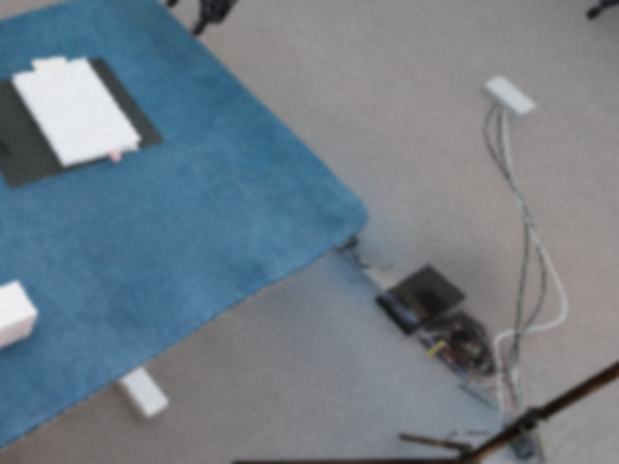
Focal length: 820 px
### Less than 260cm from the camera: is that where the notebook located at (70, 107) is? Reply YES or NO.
YES

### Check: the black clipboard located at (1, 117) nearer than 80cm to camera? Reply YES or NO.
NO

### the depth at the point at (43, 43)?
~147cm

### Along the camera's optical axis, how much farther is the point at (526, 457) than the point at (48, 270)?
~117cm

